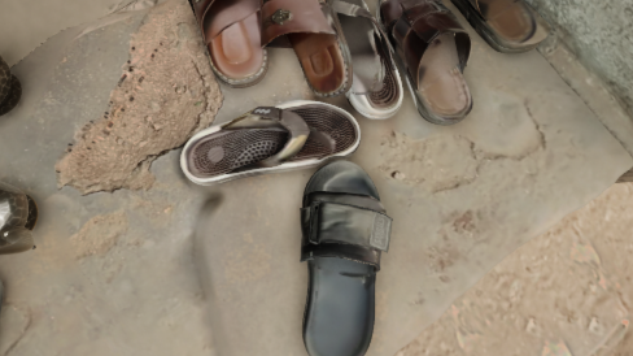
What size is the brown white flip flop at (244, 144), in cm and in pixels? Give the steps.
Actual size ≈ 26.5 cm
Edges: (180, 156), (357, 124)
Size in the image = √((357 − 180)² + (156 − 124)²) = 180 px
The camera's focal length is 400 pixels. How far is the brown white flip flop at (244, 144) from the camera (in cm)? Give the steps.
Depth = focal length × actual size / size in the image = 400 × 26.5 / 180 = 58.9 cm
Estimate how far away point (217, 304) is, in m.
0.562
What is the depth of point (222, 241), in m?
0.584
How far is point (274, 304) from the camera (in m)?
0.569
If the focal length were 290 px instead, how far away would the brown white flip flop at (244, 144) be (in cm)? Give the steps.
Depth = focal length × actual size / size in the image = 290 × 26.5 / 180 = 42.7 cm
